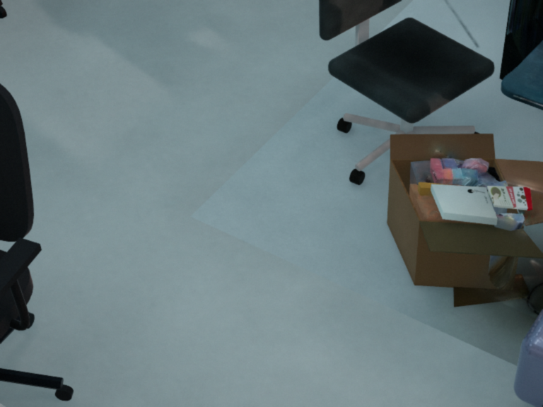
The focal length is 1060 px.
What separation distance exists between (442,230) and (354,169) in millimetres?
711

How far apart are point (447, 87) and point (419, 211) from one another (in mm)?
539

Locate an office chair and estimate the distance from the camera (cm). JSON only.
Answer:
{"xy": [435, 72], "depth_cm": 396.8}

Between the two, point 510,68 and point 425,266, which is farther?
point 510,68

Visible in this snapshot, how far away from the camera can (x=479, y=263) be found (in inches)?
144.80

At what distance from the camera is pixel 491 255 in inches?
137.38

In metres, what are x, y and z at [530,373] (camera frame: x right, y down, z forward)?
(0.771, 0.506, 3.148)

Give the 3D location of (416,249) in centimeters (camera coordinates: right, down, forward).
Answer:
(50.4, 16.1, 367.2)

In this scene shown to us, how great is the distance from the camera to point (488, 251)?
11.462 feet

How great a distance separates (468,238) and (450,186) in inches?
8.07

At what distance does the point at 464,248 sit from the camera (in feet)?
11.50

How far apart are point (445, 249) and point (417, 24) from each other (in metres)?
1.11

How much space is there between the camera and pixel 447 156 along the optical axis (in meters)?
3.80

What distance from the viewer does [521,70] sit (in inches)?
139.31

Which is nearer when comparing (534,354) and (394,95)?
(534,354)

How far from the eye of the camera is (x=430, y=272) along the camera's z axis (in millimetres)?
3734

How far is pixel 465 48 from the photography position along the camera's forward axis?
4.07 m

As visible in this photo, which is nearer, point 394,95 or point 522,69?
point 522,69
